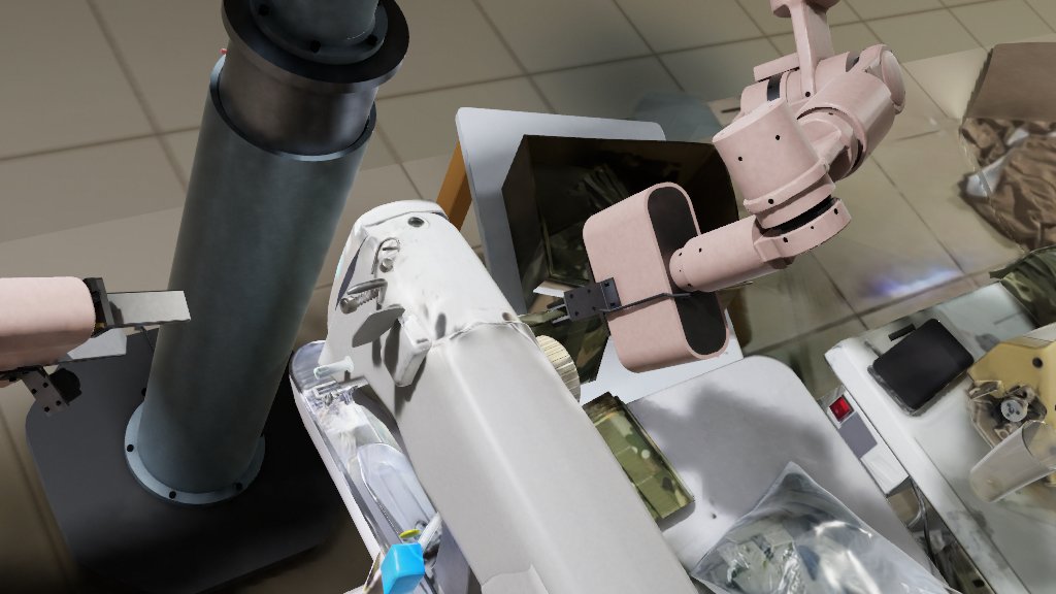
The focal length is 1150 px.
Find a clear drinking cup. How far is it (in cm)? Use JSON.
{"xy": [1034, 447], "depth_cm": 130.0}
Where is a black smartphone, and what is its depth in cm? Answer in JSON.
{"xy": [933, 350], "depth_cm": 142.0}
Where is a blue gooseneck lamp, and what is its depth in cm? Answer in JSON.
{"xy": [397, 574], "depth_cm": 88.2}
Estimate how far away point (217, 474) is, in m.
1.698
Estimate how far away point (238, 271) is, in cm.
131.1
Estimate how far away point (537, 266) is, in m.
1.568
